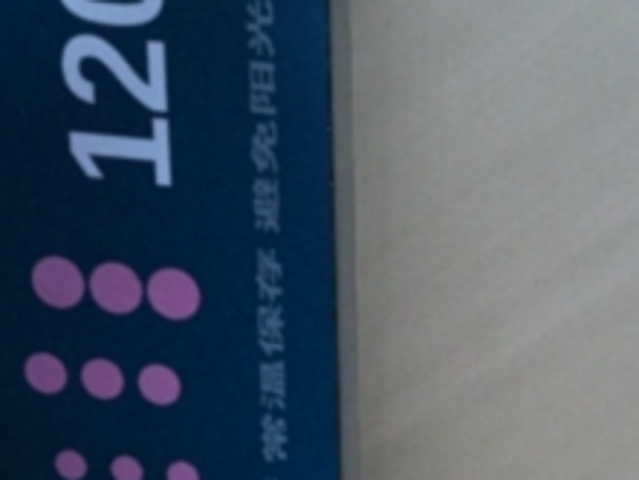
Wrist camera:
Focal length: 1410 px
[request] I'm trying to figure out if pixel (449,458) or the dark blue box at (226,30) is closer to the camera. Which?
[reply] The dark blue box at (226,30)
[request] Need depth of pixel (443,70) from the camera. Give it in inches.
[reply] 9.7 in
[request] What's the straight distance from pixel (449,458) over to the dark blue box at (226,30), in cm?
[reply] 9.4 cm
